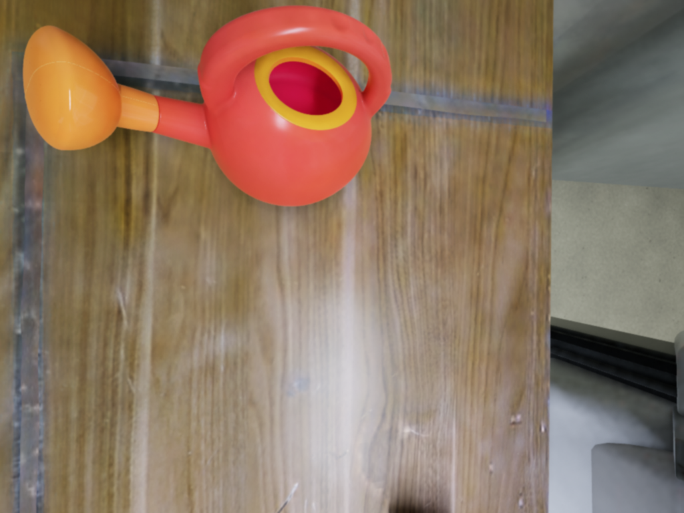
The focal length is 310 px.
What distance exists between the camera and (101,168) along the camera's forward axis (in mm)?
258

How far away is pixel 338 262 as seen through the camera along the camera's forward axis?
0.291 metres

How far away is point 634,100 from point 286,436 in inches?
38.48

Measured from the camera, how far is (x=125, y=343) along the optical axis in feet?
0.851

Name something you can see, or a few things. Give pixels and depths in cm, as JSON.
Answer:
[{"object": "red watering can", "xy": [281, 113], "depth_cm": 18.7}]

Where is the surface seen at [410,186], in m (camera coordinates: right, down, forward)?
(0.067, -0.069, 0.304)

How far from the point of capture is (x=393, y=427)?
0.298 m

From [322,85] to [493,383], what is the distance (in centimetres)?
33.6

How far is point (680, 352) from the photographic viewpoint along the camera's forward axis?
1.432 ft

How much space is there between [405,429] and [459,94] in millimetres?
337

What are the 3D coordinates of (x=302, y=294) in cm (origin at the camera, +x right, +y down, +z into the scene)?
(-3.6, 3.5, 28.5)

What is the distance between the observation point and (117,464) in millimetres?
257

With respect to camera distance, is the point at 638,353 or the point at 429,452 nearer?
the point at 429,452

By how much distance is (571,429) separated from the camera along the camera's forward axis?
526 millimetres

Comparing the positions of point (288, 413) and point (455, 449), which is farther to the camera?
point (455, 449)

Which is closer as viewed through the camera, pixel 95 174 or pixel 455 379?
pixel 95 174

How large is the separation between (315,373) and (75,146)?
0.236 meters

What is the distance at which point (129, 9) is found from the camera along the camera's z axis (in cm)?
26.3
